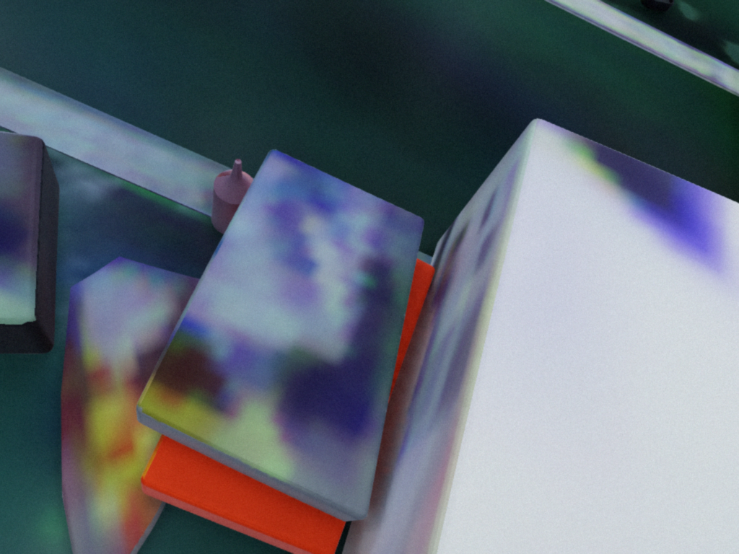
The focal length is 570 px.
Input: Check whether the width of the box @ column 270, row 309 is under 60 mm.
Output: no
